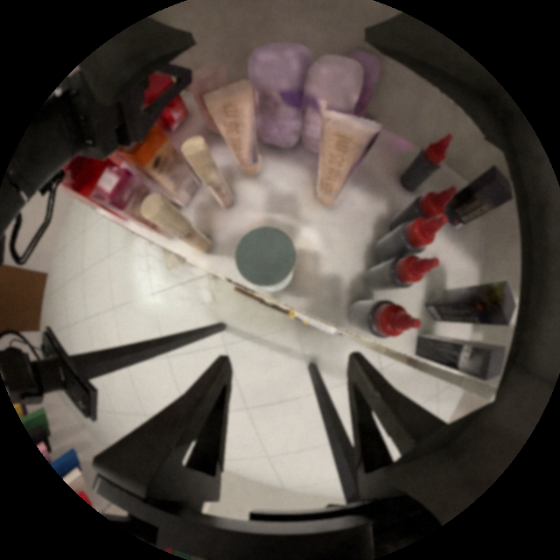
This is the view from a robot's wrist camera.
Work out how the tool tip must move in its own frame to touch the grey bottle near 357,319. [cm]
right: 6.1 centimeters; down: 2.6 centimeters; forward: 6.1 centimeters
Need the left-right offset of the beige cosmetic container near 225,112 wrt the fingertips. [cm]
left: 5.2 centimeters
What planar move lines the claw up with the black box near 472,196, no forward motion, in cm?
right: 20.8 centimeters; up: 9.6 centimeters
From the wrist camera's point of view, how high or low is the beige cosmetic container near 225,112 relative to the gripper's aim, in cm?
up: 14.3 centimeters
